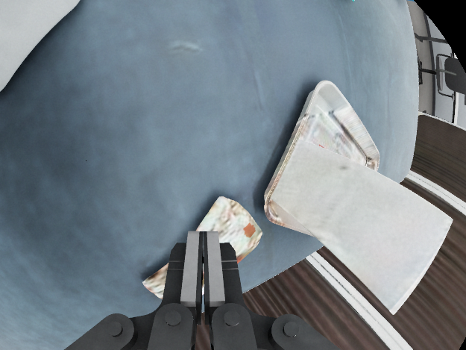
Seen from the wrist camera, the white cardboard box @ column 341, row 192 is offset from the fingertips by 12.7 centimeters to the right.
Pixel column 68, row 199 is located 14.6 centimeters from the end effector's fingertips.
Along the tool axis, pixel column 230, row 215 sits beyond the tool tip by 9.8 centimeters.
From the end effector fingertips to pixel column 203, row 143 it is 12.1 centimeters.
